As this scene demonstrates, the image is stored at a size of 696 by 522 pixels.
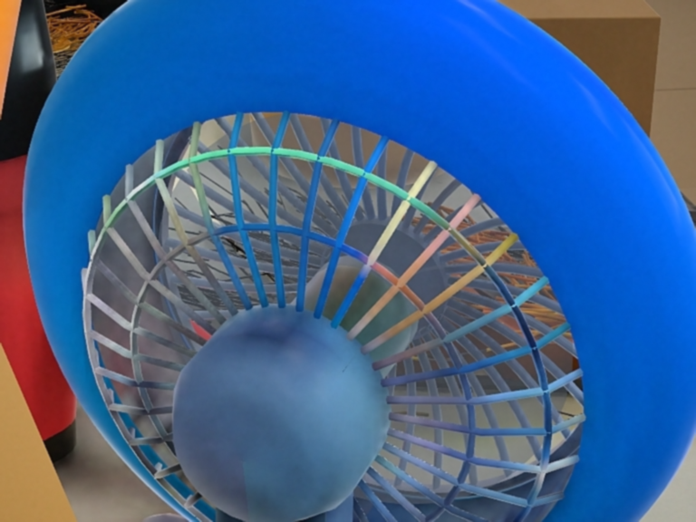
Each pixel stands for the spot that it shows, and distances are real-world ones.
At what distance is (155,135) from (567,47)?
78.18 inches

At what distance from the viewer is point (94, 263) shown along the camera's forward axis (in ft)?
2.078

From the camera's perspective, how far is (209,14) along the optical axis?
589 millimetres

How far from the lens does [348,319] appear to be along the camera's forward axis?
620 mm

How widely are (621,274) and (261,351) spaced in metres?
0.115

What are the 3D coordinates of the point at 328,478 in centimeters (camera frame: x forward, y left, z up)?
(57.9, 0.6, -6.8)

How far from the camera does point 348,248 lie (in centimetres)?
57.9

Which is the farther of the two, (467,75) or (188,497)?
(188,497)

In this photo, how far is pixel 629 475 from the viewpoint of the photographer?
60.7cm

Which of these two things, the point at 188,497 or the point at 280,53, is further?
the point at 188,497

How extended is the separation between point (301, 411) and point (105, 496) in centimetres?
24.4

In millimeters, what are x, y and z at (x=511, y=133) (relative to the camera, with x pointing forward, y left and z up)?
(563, -50, 39)

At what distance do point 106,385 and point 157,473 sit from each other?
38 mm

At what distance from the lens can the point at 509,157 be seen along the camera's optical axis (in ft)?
1.853

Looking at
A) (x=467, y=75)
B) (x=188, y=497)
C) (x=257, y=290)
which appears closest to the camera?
(x=467, y=75)

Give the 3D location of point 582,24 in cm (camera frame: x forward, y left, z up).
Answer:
(253.8, -32.3, 32.7)

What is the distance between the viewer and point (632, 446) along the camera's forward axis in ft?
1.968

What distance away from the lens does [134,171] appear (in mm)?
650

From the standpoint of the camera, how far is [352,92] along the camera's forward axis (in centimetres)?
57.5

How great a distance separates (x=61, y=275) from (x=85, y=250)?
0.056 ft

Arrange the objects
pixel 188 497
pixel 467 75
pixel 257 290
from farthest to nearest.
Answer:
pixel 188 497 → pixel 257 290 → pixel 467 75

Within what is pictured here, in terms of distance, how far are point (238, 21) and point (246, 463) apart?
0.460 ft

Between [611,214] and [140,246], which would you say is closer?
[611,214]
